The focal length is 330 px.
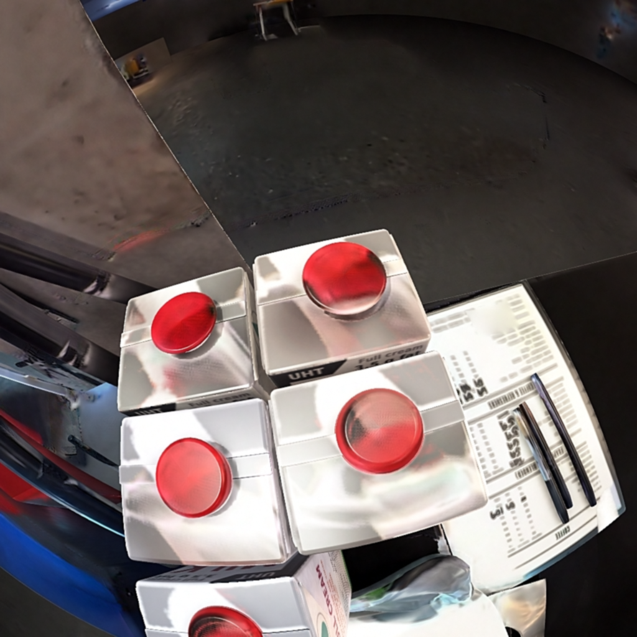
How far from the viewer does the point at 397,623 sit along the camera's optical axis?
0.177 meters

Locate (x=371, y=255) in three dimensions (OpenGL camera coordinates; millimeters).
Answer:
(24, 29, -147)

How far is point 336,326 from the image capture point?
14.2cm

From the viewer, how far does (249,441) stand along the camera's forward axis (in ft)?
0.397

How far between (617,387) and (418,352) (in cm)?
34.8

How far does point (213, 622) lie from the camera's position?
3.10 inches

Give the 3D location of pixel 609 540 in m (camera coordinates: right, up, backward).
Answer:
(0.314, -0.239, -0.188)

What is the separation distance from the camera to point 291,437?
120 millimetres

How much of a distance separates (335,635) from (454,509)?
3.69 inches

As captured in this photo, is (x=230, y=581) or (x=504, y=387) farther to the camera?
(x=504, y=387)

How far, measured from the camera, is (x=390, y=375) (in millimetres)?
128

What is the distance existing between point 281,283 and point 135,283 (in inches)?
6.52

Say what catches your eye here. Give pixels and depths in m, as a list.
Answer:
- milk carton [331, 514]: 0.104 m
- black pens [557, 421]: 0.261 m
- black pen [548, 478]: 0.234 m

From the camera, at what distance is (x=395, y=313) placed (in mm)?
142

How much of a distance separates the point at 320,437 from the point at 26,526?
95.4 cm

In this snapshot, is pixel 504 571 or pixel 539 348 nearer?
pixel 504 571

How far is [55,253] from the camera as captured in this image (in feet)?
0.585

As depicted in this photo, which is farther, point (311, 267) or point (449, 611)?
point (449, 611)
